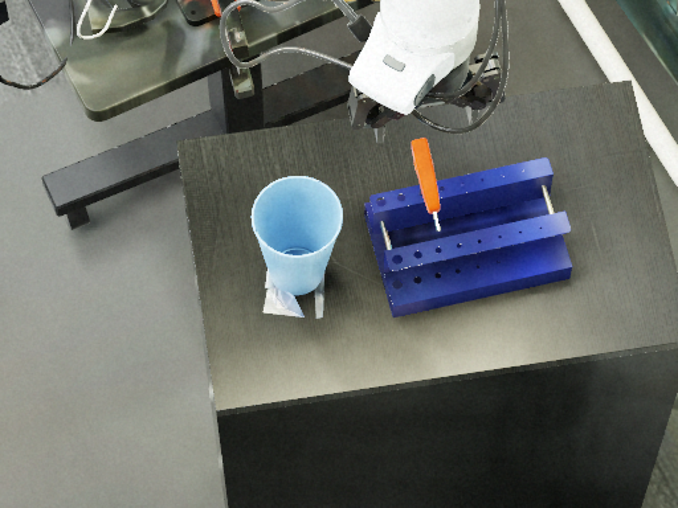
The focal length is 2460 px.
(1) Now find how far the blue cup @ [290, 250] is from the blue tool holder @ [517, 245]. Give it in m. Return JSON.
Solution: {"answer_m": 0.24}
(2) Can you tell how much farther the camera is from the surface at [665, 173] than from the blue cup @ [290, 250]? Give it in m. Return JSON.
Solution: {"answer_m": 1.12}
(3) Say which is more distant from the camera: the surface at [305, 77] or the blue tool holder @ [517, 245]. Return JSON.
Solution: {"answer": "surface at [305, 77]"}
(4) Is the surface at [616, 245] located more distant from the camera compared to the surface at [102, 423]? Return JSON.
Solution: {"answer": false}
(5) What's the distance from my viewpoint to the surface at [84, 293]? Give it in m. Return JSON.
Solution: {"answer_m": 3.61}
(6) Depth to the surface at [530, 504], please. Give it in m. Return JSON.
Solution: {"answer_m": 2.91}
